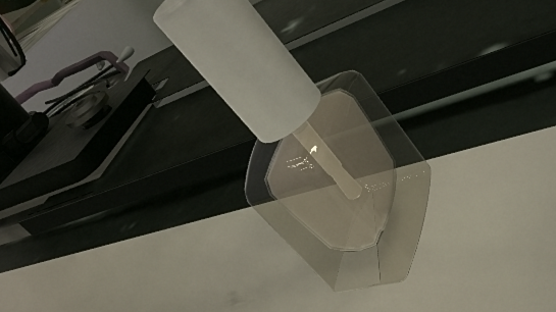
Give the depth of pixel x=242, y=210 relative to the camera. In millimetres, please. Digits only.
186
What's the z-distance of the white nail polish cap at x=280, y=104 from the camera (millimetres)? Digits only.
117
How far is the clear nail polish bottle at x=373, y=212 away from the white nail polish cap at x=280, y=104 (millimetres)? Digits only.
28
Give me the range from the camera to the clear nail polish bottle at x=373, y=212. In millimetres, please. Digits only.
122
